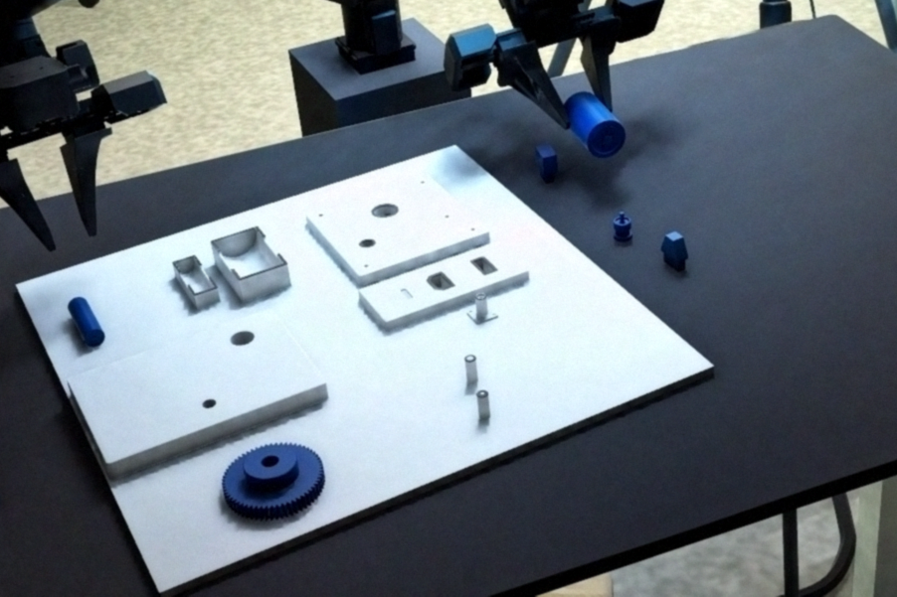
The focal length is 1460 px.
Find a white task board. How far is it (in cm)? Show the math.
Pixel: (296, 329)
Endpoints: (88, 442), (571, 243)
Size in pixels = √((571 − 88)² + (442 − 243)²) = 522 px
True size ≈ 38.5 cm
Distance = focal length × true size ÷ size in pixels = 1460 × 38.5 ÷ 522 = 107.7 cm
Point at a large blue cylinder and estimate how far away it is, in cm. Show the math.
Pixel: (589, 126)
Endpoints: (577, 138), (609, 111)
Size in pixels = √((609 − 577)² + (138 − 111)²) = 42 px
True size ≈ 3.3 cm
Distance = focal length × true size ÷ size in pixels = 1460 × 3.3 ÷ 42 = 114.7 cm
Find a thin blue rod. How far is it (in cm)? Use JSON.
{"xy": [90, 331], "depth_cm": 103.9}
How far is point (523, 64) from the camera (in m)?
1.189
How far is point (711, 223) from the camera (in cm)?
113.5
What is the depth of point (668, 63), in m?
1.389
